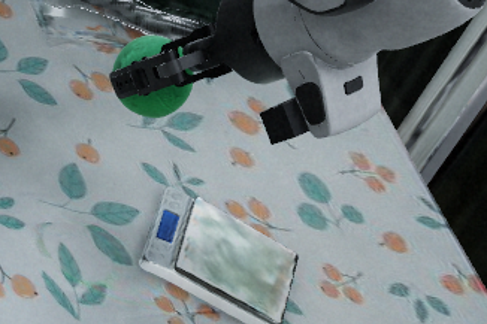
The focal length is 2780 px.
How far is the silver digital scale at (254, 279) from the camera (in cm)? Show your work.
Actual size ~ 12.5 cm
Opposite edges: (151, 222), (288, 295)
Apparent size = sqrt((288 - 151)**2 + (295 - 222)**2) = 155 px
Depth = focal length * actual size / apparent size = 2780 * 12.5 / 155 = 224.2 cm
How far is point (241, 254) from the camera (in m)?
2.248
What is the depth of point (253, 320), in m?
2.214
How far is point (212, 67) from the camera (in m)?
2.079
